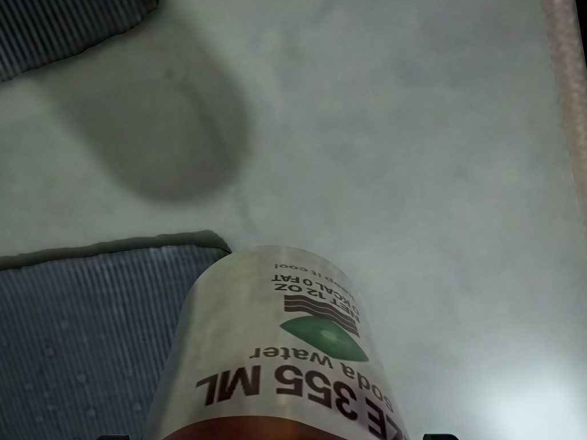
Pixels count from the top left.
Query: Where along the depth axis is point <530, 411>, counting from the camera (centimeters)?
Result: That's 30.4 centimeters.
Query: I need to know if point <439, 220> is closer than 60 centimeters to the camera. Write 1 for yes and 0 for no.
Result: 1
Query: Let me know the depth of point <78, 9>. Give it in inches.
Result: It's 9.5 inches away.
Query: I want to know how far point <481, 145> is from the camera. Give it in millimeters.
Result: The camera is 264 millimeters from point <481, 145>.
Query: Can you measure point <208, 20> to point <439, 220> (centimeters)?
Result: I'd say 13.0 centimeters.
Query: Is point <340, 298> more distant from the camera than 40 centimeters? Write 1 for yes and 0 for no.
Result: 0
